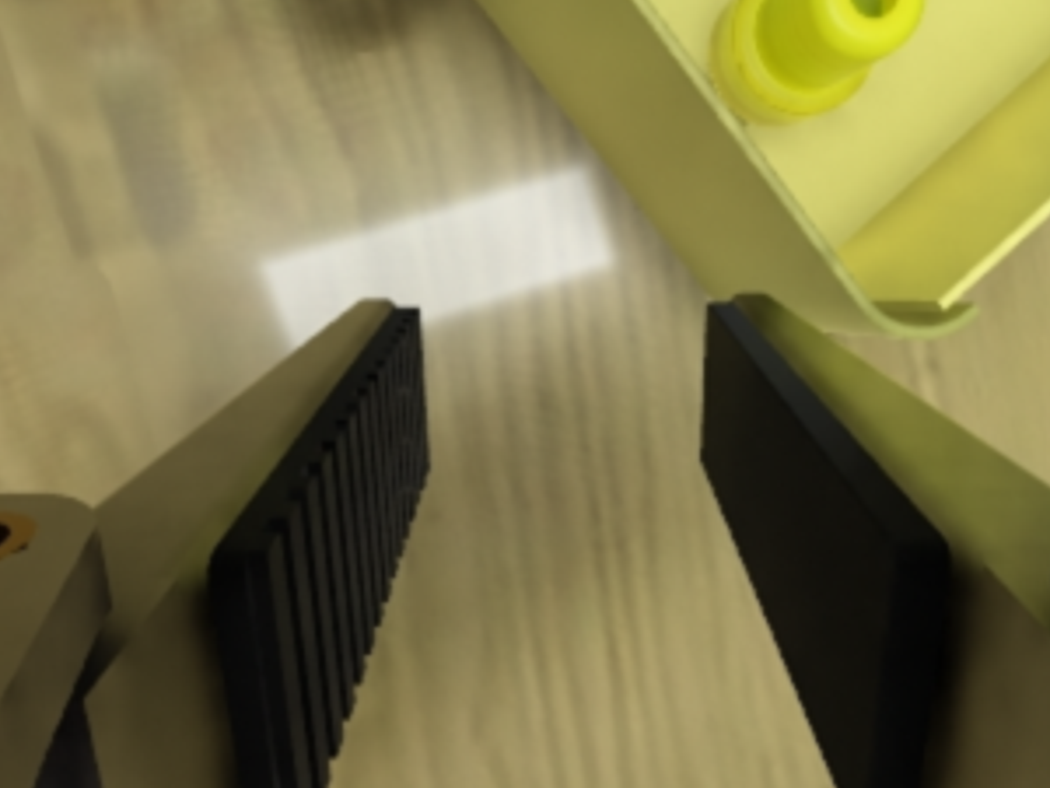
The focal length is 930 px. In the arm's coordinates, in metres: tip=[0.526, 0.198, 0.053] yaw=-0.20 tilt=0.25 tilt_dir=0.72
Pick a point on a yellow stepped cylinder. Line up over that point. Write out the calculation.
Yellow stepped cylinder: pixel (806, 29)
Spot straight below the gripper: (505, 353)
Offset right in the picture ≈ 0.042 m
Offset up in the picture ≈ 0.049 m
Picture right, in the arm's axes = (cos(yaw), sin(yaw)) = (cos(-0.20), sin(-0.20)) = (0.980, -0.199)
Picture up, in the arm's axes = (-sin(yaw), cos(yaw)) = (0.199, 0.980)
Move = offset right × picture right + offset up × picture up = 0.042 × (0.980, -0.199) + 0.049 × (0.199, 0.980) = (0.051, 0.040) m
New position = tip + move = (0.526, 0.198) + (0.051, 0.040) = (0.577, 0.238) m
Length of the move = √(0.051² + 0.040²) = 0.065 m
Lined up before moving (within 0.02 m)? 0.065 ≥ 0.02, so no
